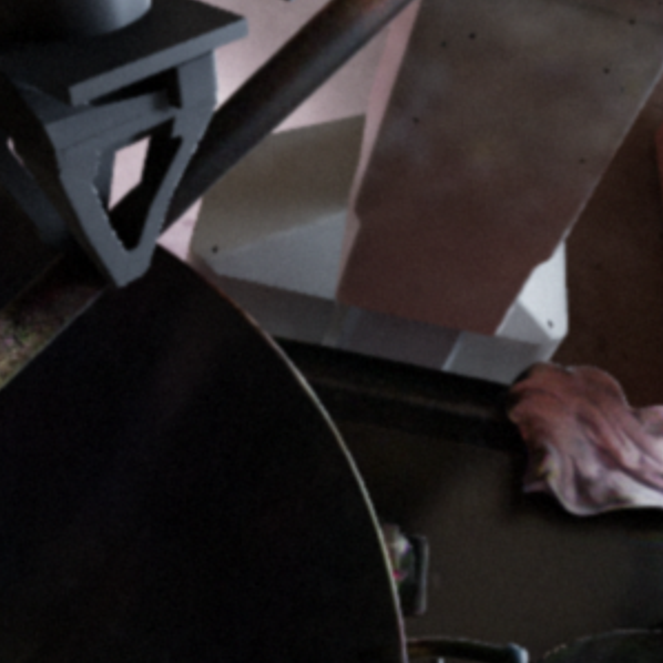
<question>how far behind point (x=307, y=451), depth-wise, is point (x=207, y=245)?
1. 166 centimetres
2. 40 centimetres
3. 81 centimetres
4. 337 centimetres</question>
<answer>3</answer>
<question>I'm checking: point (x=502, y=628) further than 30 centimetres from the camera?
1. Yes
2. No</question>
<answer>1</answer>
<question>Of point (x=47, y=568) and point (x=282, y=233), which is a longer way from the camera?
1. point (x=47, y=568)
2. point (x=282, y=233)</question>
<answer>2</answer>
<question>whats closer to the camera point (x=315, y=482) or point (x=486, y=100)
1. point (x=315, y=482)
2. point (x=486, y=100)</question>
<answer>1</answer>
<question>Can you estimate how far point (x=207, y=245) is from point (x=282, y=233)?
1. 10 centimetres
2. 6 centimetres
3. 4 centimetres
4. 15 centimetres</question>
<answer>1</answer>
